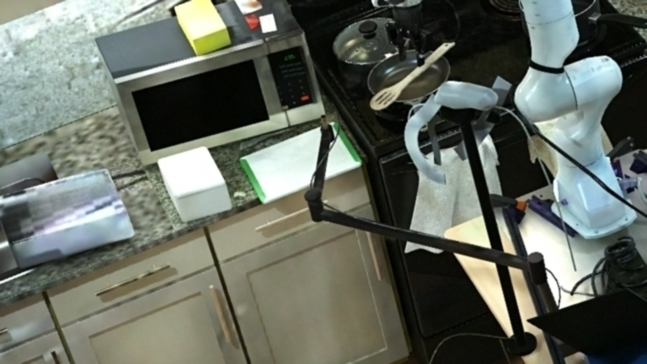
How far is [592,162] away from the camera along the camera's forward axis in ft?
16.05

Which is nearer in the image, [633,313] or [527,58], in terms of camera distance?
[633,313]

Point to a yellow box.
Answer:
(208,23)

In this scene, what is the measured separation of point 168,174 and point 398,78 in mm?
658

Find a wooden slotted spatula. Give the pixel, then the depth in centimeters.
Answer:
[375, 106], 522.8 centimeters

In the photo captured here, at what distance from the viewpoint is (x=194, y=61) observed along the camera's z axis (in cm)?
523.0

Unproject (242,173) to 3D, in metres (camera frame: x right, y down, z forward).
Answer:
(-0.209, -0.021, 5.312)

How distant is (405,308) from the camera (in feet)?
18.69

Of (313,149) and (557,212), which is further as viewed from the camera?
(313,149)

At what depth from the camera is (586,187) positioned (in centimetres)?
490.1

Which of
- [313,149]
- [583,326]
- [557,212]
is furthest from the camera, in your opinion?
[313,149]

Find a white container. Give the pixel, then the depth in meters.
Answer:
[182, 179], 5.177 meters

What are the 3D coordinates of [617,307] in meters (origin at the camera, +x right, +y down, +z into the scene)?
(0.633, 0.272, 4.452)

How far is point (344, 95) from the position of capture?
537.4 cm

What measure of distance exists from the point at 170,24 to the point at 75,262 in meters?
0.68

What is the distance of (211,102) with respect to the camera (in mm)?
5312

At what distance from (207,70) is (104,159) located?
0.43 metres

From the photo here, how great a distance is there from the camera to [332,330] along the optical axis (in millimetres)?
5611

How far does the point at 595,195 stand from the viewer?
4.90 metres

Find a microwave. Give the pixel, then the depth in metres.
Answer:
(176, 87), 5.266 metres

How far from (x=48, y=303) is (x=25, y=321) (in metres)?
0.07
